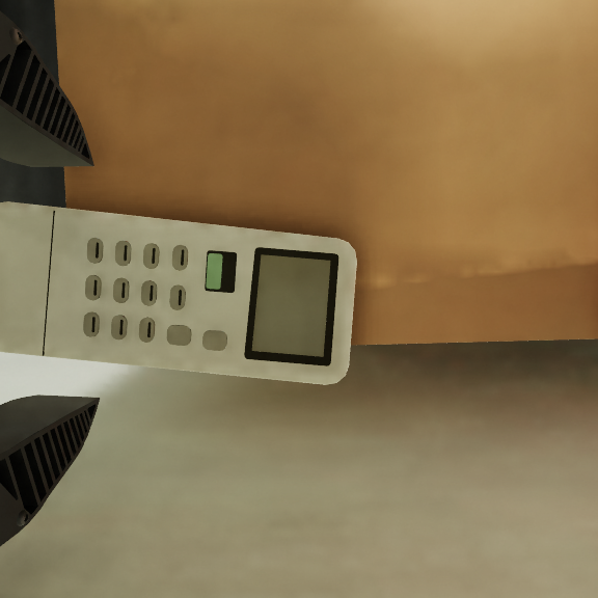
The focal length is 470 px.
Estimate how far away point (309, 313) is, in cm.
17.3
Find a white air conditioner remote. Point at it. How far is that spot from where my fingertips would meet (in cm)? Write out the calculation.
Where the fingertips would meet: at (82, 282), depth ~ 17.8 cm
White air conditioner remote: at (224, 286), depth ~ 17.2 cm
Ahead = object depth - fingertip depth = 17.2 - 17.8 = -0.6 cm
Right of the fingertips ~ 5.5 cm
Down from the fingertips ~ 0.1 cm
Straight-line distance = sqrt(ahead**2 + right**2 + down**2) = sqrt((-0.6)**2 + 5.5**2 + 0.1**2) = 5.5 cm
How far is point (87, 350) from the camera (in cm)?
17.4
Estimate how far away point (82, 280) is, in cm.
17.2
